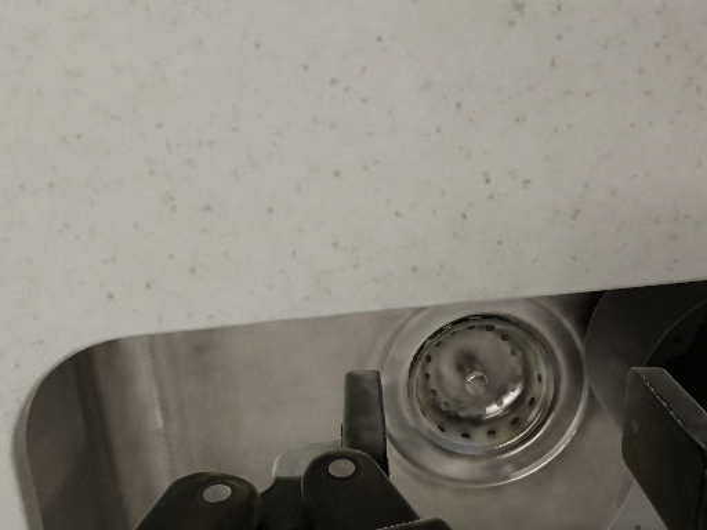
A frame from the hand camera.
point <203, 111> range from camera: 9.2 in.
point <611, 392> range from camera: 14.9 in.
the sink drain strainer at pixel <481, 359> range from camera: 18.2 in.
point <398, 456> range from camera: 17.3 in.
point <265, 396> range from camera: 16.7 in.
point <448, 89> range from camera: 9.4 in.
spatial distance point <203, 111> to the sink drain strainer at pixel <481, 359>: 10.8 in.
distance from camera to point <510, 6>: 9.1 in.
